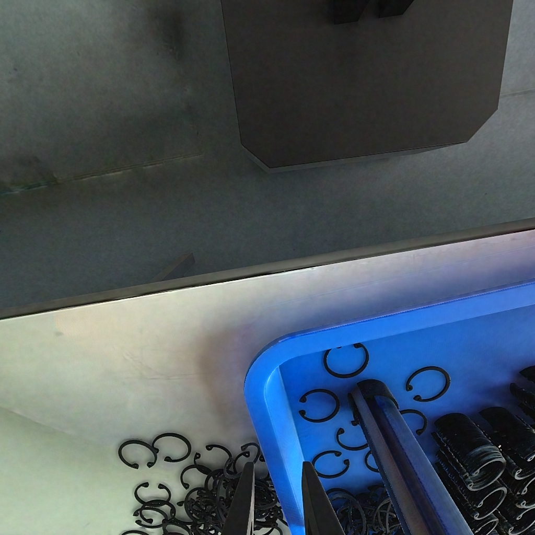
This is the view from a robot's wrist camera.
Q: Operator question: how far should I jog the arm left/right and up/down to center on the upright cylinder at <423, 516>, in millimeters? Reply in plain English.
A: Move the gripper 75 mm right and 51 mm down.
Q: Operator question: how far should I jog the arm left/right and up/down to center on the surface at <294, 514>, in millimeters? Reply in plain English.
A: Move the gripper 19 mm right and 160 mm down.
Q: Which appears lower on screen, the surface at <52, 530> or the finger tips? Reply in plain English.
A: In the image, the surface at <52, 530> appears lower than the finger tips.
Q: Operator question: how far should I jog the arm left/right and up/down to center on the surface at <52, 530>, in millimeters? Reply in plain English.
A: Move the gripper 238 mm left and 245 mm down.
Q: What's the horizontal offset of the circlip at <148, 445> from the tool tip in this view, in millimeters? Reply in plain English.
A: Roughly 113 mm left for the circlip at <148, 445>.
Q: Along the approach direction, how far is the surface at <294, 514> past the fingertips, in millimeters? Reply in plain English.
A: About 67 mm along the axis.
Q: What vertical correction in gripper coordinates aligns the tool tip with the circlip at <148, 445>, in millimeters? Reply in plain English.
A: In gripper coordinates, the vertical correction needed to align with the circlip at <148, 445> is 116 mm down.
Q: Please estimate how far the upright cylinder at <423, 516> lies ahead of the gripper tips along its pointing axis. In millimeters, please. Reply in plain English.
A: 11 mm from the fingertips.
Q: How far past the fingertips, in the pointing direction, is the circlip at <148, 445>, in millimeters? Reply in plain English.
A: Approx. 94 mm.
